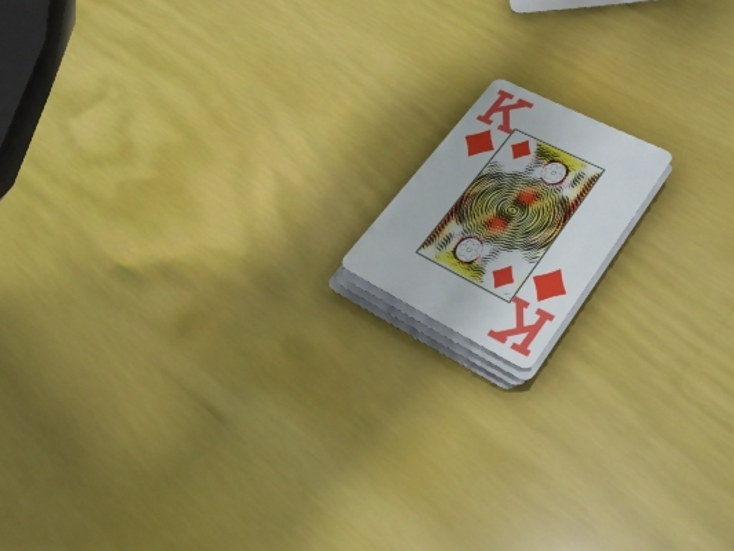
Prompt: Estimate how far pixel column 449, row 15 lies from pixel column 254, row 40 in the physical scene.
Response: The 3D distance between pixel column 254, row 40 and pixel column 449, row 15 comes to 2.8 inches.

Prompt: Do you think pixel column 254, row 40 or pixel column 55, row 331 is closer to the camera?
Response: Looking at pixel column 254, row 40 and pixel column 55, row 331, what sits nearer the lens is pixel column 55, row 331.

Prompt: closer one? pixel column 423, row 486 / pixel column 296, row 15
Response: Weighing pixel column 423, row 486 against pixel column 296, row 15 for camera distance, the nearer is pixel column 423, row 486.

Prompt: I need to know if pixel column 449, row 15 is closer than 20 inches to the camera. (yes/no)
Response: yes

Prompt: Pixel column 94, row 212 — depth?
Response: Pixel column 94, row 212 lies at roughly 10.9 inches from the camera.

Prompt: Is pixel column 19, row 234 less than 6.5 inches away from where the picture was taken? (yes/no)
Response: no

